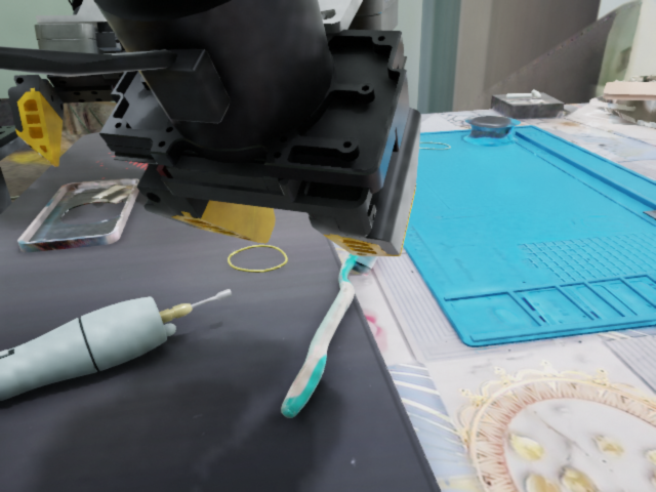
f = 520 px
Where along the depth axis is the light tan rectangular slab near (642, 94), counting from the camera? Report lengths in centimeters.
65.7 centimetres
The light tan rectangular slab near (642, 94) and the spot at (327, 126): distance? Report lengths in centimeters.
65.6 centimetres
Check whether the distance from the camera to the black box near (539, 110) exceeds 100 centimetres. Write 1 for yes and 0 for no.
0
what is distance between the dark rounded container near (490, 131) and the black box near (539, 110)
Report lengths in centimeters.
18.9 centimetres
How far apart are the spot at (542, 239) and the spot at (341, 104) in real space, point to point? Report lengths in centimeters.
31.5 centimetres
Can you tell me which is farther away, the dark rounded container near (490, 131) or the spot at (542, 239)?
The dark rounded container near (490, 131)
